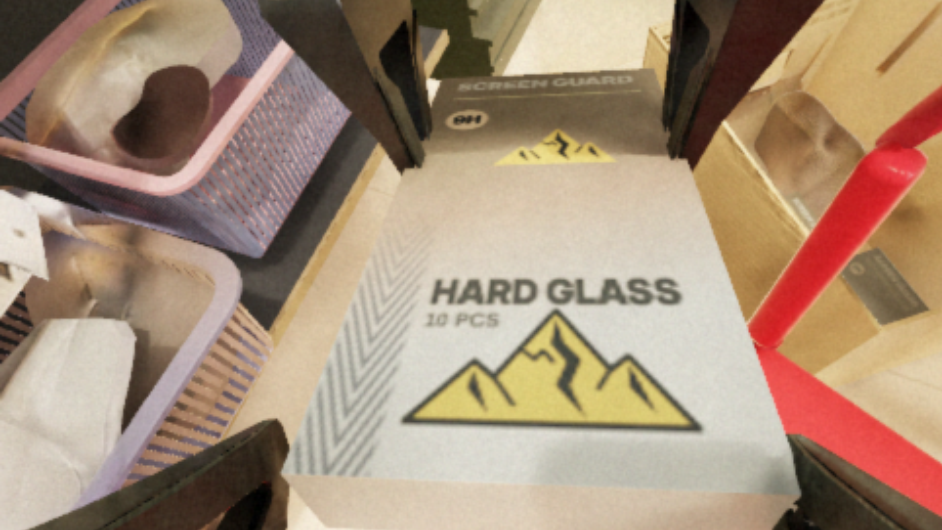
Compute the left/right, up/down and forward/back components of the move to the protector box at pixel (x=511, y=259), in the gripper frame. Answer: 0.2 in left, then 0.8 in up, then 1.9 in forward
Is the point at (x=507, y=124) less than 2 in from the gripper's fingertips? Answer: no
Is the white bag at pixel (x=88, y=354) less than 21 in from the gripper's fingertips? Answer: yes
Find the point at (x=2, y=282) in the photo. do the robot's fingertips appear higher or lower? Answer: lower
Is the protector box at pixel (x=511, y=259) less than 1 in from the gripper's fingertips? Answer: no
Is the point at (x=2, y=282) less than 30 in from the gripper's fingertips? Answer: yes
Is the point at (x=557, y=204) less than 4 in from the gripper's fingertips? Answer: yes
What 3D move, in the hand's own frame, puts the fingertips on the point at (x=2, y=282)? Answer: 13.0 in left, then 2.5 in down, then 7.2 in forward
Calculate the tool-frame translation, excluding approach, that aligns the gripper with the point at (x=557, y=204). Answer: 0.3 in right, then 1.1 in up
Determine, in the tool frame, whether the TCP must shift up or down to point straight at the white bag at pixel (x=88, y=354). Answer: down
